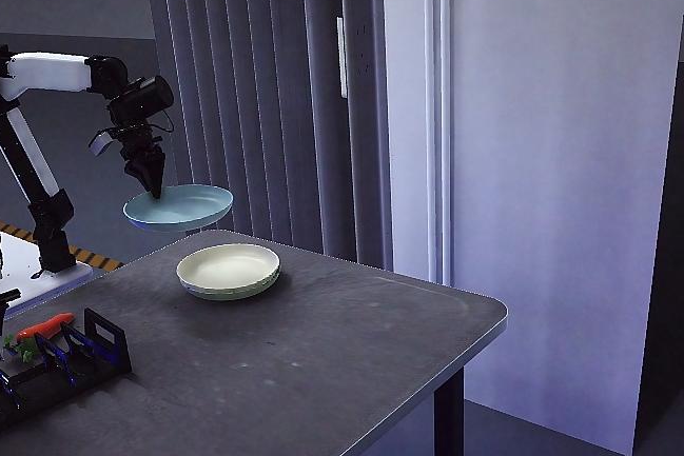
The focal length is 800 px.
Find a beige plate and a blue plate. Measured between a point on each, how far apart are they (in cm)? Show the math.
Beige plate: pixel (220, 261), depth ≈ 161.1 cm
Blue plate: pixel (212, 205), depth ≈ 148.6 cm
Offset across the image ≈ 10.0 cm
Depth offset = 161.1 − 148.6 = 12.5 cm
Distance = √(offset across the image² + depth offset²) = √(10.0² + 12.5²) = 16.0 cm
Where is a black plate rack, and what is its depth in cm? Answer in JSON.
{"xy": [0, 408], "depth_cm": 121.1}
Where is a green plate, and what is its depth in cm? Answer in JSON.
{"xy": [238, 295], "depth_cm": 146.0}
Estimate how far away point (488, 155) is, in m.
2.061
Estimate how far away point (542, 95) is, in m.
1.904
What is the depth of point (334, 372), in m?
1.227
